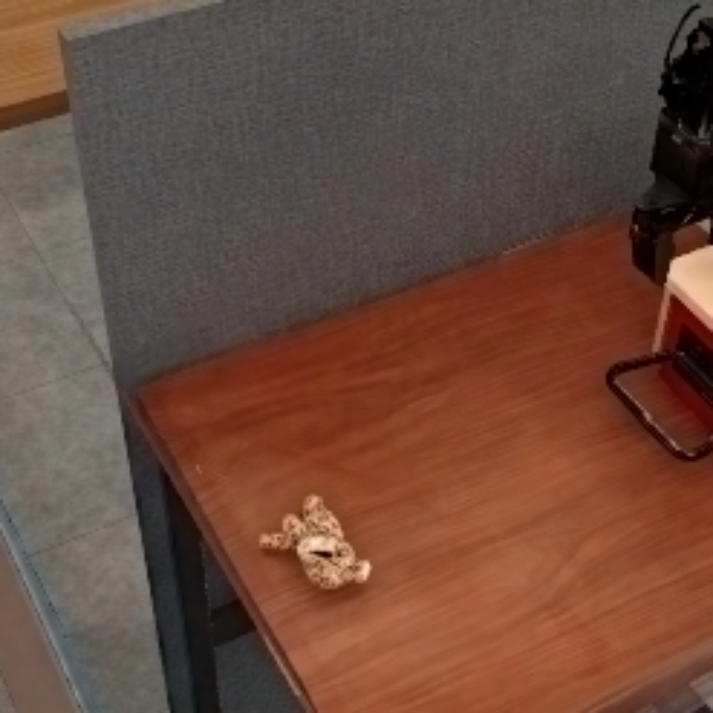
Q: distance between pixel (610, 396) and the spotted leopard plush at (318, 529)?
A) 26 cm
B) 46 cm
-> A) 26 cm
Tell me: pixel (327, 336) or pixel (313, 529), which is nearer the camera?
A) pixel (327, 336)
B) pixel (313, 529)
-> B) pixel (313, 529)
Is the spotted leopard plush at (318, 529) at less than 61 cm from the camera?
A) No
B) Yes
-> A) No
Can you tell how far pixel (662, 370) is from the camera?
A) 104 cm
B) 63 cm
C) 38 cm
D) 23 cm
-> A) 104 cm
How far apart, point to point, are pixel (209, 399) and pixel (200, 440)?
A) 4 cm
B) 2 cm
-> A) 4 cm
